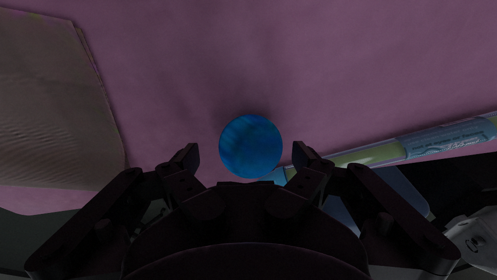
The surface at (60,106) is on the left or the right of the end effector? left
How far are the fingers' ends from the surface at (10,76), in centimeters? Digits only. 21.2
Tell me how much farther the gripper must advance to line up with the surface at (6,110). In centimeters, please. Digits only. 2.5
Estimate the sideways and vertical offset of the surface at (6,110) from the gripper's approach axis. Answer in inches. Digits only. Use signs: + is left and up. 9.3, 1.3
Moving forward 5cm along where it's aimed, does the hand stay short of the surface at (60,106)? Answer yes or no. no
